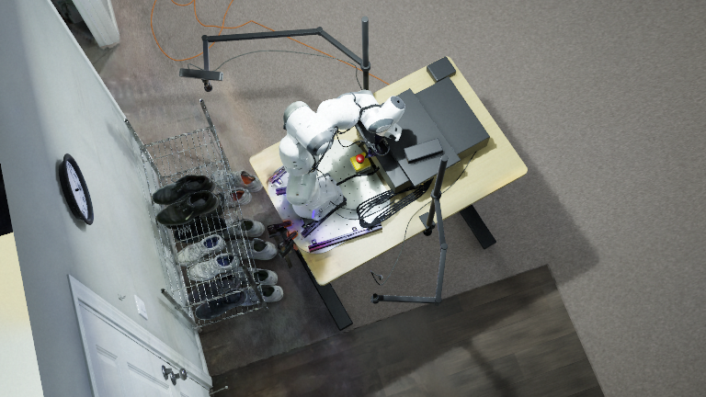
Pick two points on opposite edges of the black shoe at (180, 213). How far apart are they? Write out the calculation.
True size ~ 30.2 cm
Endpoints: (162, 224), (215, 195)
Size in pixels = sqrt((215 - 162)**2 + (224 - 195)**2) = 60 px
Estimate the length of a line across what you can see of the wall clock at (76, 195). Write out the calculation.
True size ~ 23.1 cm
Endpoints: (64, 156), (86, 224)
Size in pixels = sqrt((86 - 64)**2 + (224 - 156)**2) = 71 px
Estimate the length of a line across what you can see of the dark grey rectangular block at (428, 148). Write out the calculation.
True size ~ 16.1 cm
Endpoints: (405, 156), (441, 145)
Size in pixels = sqrt((441 - 405)**2 + (156 - 145)**2) = 38 px
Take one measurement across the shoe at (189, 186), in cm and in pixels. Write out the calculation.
True size ~ 31.6 cm
Endpoints: (151, 197), (212, 180)
Size in pixels = sqrt((212 - 151)**2 + (197 - 180)**2) = 63 px
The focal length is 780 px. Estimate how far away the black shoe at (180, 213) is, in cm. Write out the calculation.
Depth = focal length * true size / size in pixels = 780 * 30.2 / 60 = 392.6 cm
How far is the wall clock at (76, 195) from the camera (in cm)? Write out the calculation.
Depth = focal length * true size / size in pixels = 780 * 23.1 / 71 = 253.8 cm
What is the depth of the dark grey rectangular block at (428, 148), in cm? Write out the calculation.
Depth = focal length * true size / size in pixels = 780 * 16.1 / 38 = 330.5 cm
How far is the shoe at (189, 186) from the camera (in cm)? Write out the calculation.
Depth = focal length * true size / size in pixels = 780 * 31.6 / 63 = 391.2 cm
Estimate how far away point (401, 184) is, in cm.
335.3
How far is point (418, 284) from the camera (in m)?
4.405
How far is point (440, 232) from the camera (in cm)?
300.7
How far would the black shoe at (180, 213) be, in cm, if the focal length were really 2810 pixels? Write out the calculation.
Depth = focal length * true size / size in pixels = 2810 * 30.2 / 60 = 1414.4 cm
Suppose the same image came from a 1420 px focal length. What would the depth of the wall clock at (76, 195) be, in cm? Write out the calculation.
Depth = focal length * true size / size in pixels = 1420 * 23.1 / 71 = 462.0 cm
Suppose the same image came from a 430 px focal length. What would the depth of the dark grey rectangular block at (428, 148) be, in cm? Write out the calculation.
Depth = focal length * true size / size in pixels = 430 * 16.1 / 38 = 182.2 cm
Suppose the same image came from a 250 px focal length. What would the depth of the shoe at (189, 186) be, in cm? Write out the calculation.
Depth = focal length * true size / size in pixels = 250 * 31.6 / 63 = 125.4 cm
